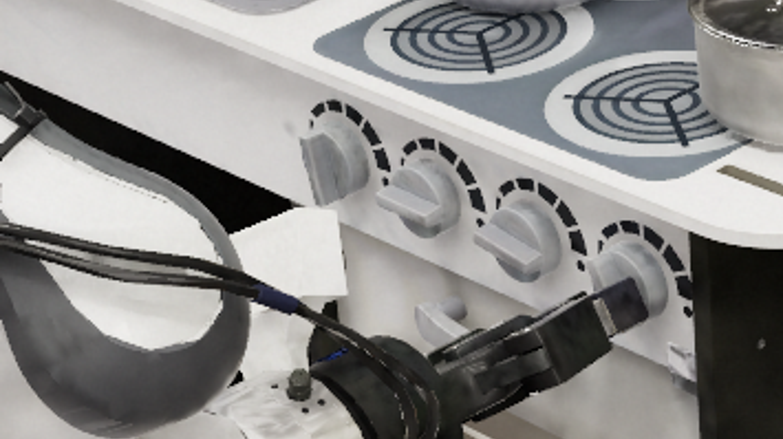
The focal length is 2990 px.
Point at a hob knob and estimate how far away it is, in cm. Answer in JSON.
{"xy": [420, 212], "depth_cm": 148.0}
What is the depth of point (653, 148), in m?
1.401
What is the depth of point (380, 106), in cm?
150.8
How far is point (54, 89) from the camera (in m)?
1.738
